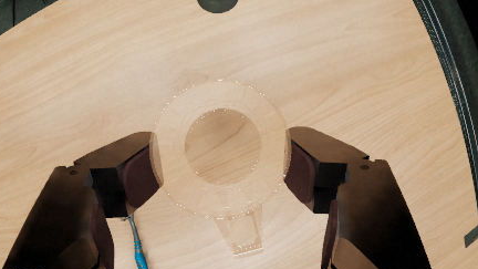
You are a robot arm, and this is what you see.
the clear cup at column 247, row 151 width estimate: 8 cm.
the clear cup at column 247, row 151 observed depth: 25 cm.
